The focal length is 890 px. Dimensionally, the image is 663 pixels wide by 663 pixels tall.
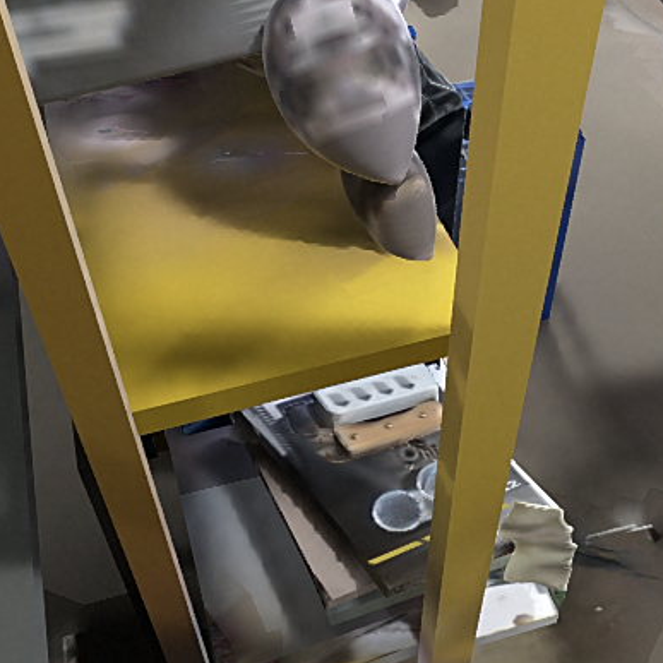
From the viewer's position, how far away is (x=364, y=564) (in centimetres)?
91.8

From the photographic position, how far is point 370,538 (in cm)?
92.7

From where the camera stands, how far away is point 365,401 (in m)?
1.027

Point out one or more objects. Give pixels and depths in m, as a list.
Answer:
- tan block (410, 418): 1.031 m

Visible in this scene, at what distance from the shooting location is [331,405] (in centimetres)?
102.4

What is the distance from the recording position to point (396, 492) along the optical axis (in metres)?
0.972

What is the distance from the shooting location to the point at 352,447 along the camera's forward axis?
39.26 inches

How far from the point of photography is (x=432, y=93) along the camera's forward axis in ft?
3.078

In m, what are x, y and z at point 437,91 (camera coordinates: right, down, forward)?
(0.113, -0.250, 0.942)

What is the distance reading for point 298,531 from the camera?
0.976 meters

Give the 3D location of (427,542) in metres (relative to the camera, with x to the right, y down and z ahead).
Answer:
(0.102, 0.224, 0.924)
